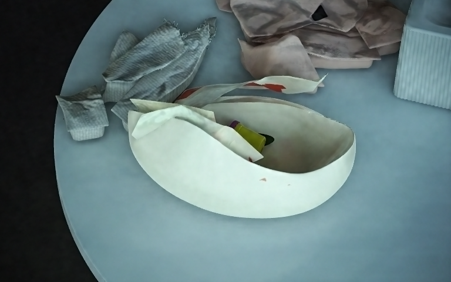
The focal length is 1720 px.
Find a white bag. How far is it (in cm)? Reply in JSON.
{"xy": [219, 165], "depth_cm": 247.6}
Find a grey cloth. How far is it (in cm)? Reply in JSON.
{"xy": [141, 74], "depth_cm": 267.2}
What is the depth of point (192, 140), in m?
2.476
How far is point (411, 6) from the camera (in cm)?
262.0
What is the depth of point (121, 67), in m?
2.699
